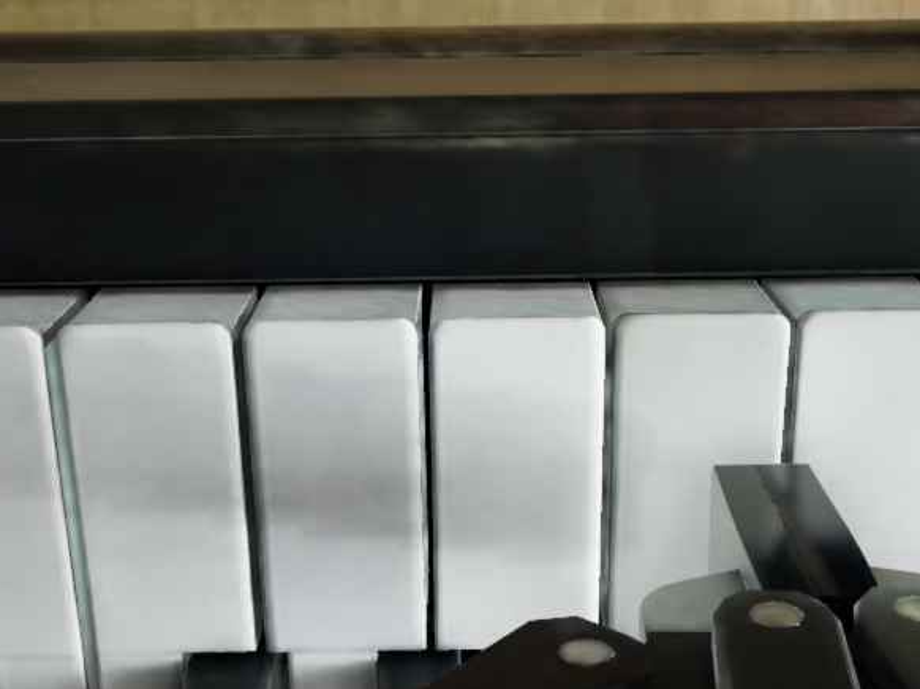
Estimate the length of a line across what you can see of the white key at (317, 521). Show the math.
True size ≈ 2.3 cm
Endpoints: (256, 523), (426, 518)
Size in the image = √((426 - 256)² + (523 - 518)²) = 170 px
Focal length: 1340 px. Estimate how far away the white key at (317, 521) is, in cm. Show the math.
Distance from the camera = focal length × true size / size in the image = 1340 × 2.3 / 170 = 18.1 cm
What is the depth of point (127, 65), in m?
0.231
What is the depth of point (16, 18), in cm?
88.2
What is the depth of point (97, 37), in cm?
23.9
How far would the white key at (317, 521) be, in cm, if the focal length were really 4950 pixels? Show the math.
Distance from the camera = focal length × true size / size in the image = 4950 × 2.3 / 170 = 67.0 cm
